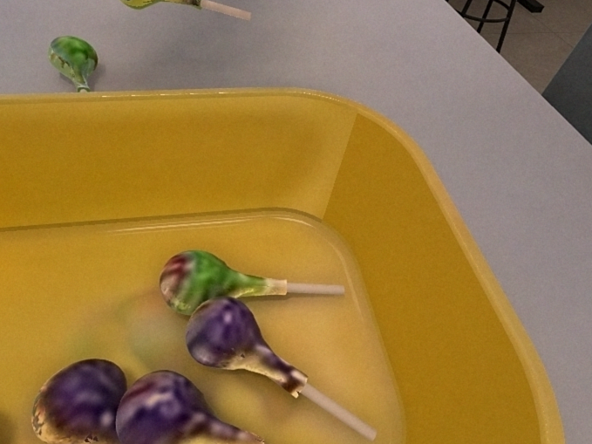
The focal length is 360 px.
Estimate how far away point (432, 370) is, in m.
0.12
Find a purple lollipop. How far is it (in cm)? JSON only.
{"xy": [80, 403], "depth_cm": 11.4}
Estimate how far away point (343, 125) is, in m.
0.15
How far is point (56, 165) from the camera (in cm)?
15.4
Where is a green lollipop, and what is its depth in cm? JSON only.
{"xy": [73, 59], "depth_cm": 24.5}
